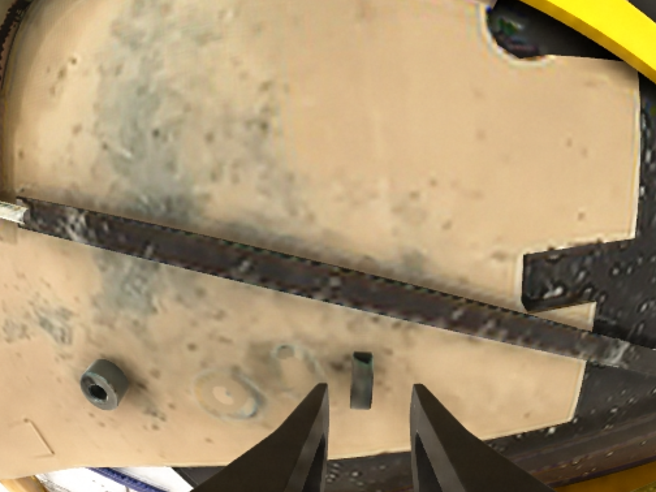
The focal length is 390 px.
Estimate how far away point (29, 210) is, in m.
0.09
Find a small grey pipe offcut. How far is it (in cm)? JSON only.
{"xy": [108, 389], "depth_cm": 12.6}
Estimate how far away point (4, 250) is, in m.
0.11
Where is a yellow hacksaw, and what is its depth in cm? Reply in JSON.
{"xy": [642, 50], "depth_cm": 7.0}
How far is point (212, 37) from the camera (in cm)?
8.3
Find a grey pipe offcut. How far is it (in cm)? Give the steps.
Position in the image: (361, 401)
Edge pixels: (361, 351), (361, 409)
Span in pixels = 409 - 351 = 58 px
True span ≈ 1.8 cm
Distance from the camera = focal length * true span / span in pixels = 390 * 1.8 / 58 = 12.1 cm
